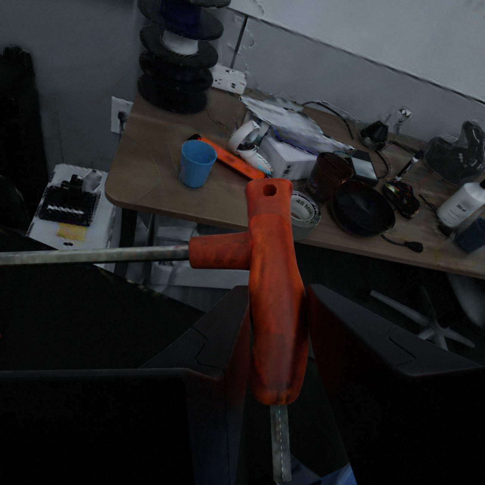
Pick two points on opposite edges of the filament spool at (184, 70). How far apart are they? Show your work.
Real size ≈ 20.0 cm
Edges: (139, 58), (213, 79)
Apparent size = sqrt((213 - 139)^2 + (79 - 58)^2) = 77 px
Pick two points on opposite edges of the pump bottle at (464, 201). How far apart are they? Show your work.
Real size ≈ 7.5 cm
Edges: (456, 191), (473, 212)
Apparent size = sqrt((473 - 456)^2 + (212 - 191)^2) = 27 px
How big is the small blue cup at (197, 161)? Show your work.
Real size ≈ 10.6 cm
Edges: (195, 189), (200, 140)
Apparent size = sqrt((200 - 195)^2 + (189 - 140)^2) = 49 px
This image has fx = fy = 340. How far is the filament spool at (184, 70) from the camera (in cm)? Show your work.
Distance from the camera = focal length * real size / apparent size = 340 * 20.0 / 77 = 88.3 cm
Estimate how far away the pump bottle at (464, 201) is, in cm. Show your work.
Distance from the camera = focal length * real size / apparent size = 340 * 7.5 / 27 = 94.4 cm
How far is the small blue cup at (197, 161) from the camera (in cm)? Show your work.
Distance from the camera = focal length * real size / apparent size = 340 * 10.6 / 49 = 73.6 cm
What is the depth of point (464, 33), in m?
1.045
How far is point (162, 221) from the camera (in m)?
1.233
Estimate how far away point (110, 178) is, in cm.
72.1
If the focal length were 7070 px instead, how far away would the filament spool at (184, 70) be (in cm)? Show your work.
Distance from the camera = focal length * real size / apparent size = 7070 * 20.0 / 77 = 1836.4 cm
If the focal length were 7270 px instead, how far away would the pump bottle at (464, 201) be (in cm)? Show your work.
Distance from the camera = focal length * real size / apparent size = 7270 * 7.5 / 27 = 2019.4 cm
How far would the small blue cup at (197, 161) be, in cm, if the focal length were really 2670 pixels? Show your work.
Distance from the camera = focal length * real size / apparent size = 2670 * 10.6 / 49 = 577.6 cm
